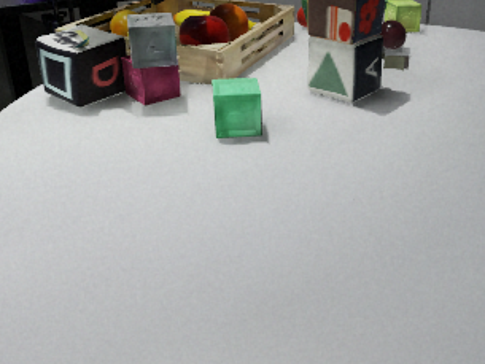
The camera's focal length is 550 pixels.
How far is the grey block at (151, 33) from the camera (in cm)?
70.9
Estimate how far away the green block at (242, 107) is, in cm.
61.7
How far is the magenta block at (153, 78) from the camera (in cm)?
76.0
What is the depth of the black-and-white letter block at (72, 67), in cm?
67.9
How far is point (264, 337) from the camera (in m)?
0.366
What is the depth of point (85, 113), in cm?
68.5
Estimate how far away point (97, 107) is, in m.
0.704
